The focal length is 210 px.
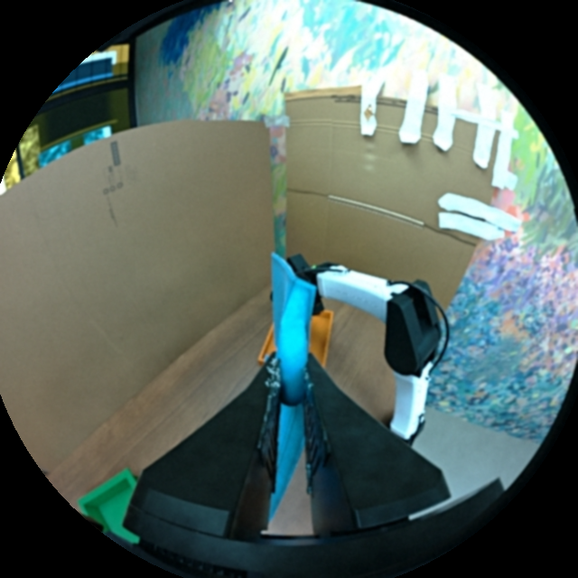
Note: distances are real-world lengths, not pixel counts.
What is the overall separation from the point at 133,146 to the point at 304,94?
24.69 inches

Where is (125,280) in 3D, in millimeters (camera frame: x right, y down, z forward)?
(-432, -23, 446)

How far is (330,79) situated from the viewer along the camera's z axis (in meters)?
0.509

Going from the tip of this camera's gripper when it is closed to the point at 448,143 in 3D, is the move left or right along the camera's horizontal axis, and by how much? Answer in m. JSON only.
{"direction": "right", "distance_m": 0.467}

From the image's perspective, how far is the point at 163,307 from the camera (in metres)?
0.583

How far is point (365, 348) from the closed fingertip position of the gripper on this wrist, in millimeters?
721

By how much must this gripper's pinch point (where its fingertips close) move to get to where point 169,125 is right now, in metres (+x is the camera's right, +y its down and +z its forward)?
(-0.305, -0.450, 0.267)

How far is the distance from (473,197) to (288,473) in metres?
0.766

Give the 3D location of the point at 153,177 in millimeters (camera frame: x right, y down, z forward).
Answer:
(-341, -280, 404)

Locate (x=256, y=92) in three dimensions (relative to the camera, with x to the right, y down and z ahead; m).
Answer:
(-0.150, -0.920, 0.681)

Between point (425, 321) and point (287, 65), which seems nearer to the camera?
point (425, 321)

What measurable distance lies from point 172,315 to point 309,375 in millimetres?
679

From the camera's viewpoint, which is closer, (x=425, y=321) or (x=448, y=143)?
(x=425, y=321)

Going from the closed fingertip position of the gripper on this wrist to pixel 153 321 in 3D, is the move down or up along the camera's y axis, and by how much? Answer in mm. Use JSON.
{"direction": "down", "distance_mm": 66}

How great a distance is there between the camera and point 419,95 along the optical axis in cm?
35.1

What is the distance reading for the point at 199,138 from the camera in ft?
1.479

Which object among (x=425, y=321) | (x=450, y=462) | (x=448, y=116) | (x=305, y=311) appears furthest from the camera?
(x=450, y=462)

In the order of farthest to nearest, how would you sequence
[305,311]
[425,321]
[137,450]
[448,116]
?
1. [137,450]
2. [448,116]
3. [425,321]
4. [305,311]

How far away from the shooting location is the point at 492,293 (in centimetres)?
58.0

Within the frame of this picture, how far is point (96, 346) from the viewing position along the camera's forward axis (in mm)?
405

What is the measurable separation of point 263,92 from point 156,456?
4.769 ft

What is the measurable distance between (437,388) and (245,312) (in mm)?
1247

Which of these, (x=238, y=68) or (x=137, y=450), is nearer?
(x=137, y=450)

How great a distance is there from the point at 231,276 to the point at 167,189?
0.420 metres

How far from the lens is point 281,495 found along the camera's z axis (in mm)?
121

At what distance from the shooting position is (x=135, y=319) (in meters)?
0.502

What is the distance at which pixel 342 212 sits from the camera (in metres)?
0.760
